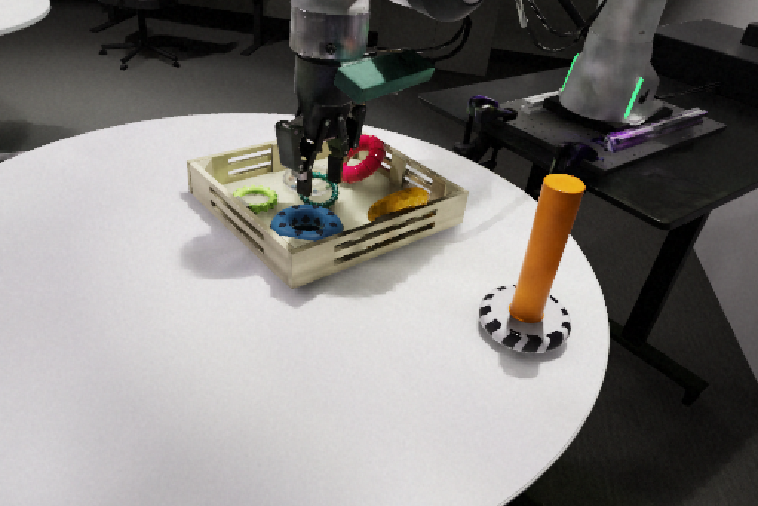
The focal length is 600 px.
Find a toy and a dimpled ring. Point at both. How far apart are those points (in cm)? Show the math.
Toy: pixel (540, 328), depth ≈ 66.1 cm
Dimpled ring: pixel (413, 195), depth ≈ 77.6 cm
Difference across the image ≈ 20.8 cm
Depth difference = 77.6 − 66.1 = 11.5 cm
Straight-line distance = √(difference across the image² + depth difference²) = √(20.8² + 11.5²) = 23.8 cm
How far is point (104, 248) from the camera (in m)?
0.761
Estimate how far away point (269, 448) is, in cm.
53.5
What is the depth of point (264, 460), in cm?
52.5
